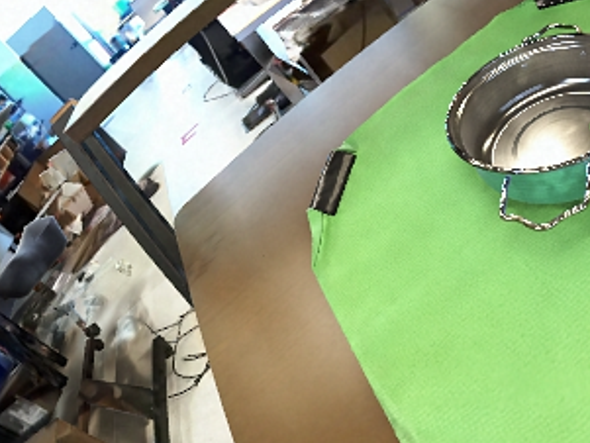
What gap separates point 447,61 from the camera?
0.325 meters

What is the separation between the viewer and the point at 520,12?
310mm

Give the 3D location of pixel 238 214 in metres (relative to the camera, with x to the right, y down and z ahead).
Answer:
(-0.042, -0.005, 0.364)

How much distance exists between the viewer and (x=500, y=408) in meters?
0.153

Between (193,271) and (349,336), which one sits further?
(193,271)

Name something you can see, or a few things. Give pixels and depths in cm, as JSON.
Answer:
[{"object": "silver pot", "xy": [518, 108], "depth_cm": 24.5}]

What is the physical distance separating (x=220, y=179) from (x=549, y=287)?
1.009ft

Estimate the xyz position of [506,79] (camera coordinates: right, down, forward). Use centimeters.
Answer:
(11.0, -7.7, 23.9)

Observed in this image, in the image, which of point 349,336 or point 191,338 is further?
point 191,338

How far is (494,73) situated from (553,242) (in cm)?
10.2

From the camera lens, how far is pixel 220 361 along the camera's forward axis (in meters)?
0.268

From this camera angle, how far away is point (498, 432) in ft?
0.484

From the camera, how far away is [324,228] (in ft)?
0.924

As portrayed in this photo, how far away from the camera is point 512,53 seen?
0.233m

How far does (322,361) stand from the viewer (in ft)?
0.728

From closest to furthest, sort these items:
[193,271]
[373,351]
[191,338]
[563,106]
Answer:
[373,351]
[563,106]
[193,271]
[191,338]

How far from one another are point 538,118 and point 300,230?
0.151 metres

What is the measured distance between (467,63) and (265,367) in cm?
23.1
